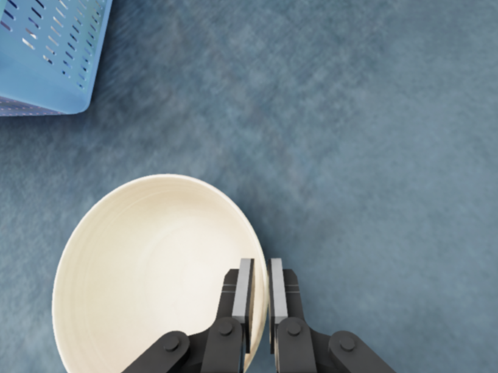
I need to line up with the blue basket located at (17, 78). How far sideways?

Left: 15.3 cm

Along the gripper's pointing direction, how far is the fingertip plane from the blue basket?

8.1 cm

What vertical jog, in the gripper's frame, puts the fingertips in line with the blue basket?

Up: 8.8 cm

